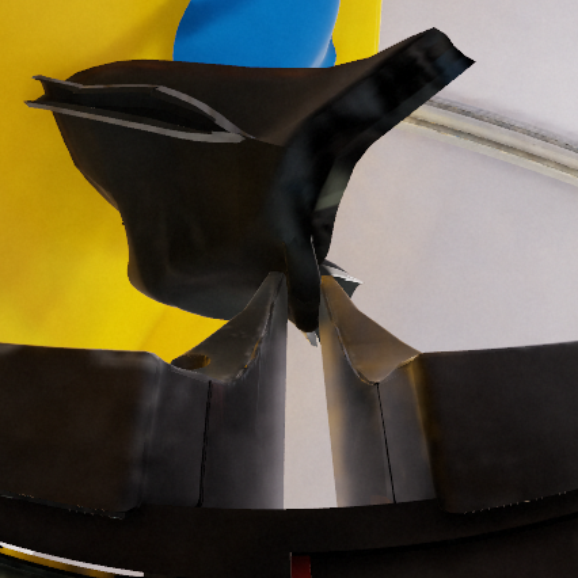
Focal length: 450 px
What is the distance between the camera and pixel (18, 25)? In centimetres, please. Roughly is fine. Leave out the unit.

12

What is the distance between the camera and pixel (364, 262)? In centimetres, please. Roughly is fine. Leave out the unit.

34

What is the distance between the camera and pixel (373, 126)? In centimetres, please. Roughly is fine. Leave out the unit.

10

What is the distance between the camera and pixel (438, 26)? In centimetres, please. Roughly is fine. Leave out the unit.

33

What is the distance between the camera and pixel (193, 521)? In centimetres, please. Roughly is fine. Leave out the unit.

3

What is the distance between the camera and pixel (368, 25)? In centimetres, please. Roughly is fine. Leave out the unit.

30

